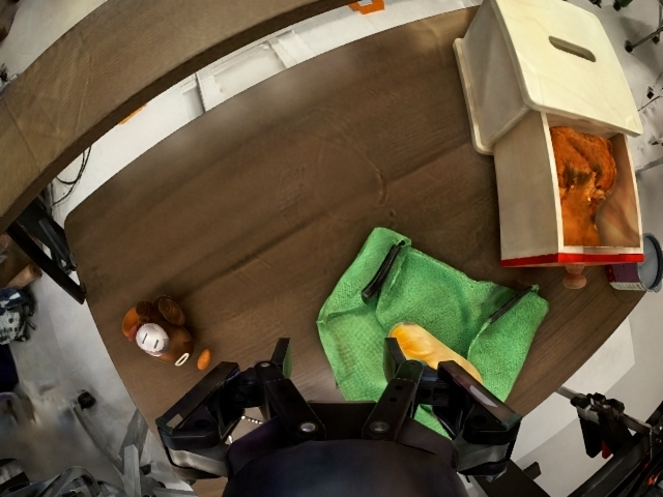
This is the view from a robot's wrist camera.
The up/down move of the end effector in its own frame that lines it up with the wooden box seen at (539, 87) is 187 mm up.
For a straight-on approach to the plush toy, shift the end effector 137 mm left and 13 mm up.
Horizontally, the wooden box is offset from the gripper to the right.
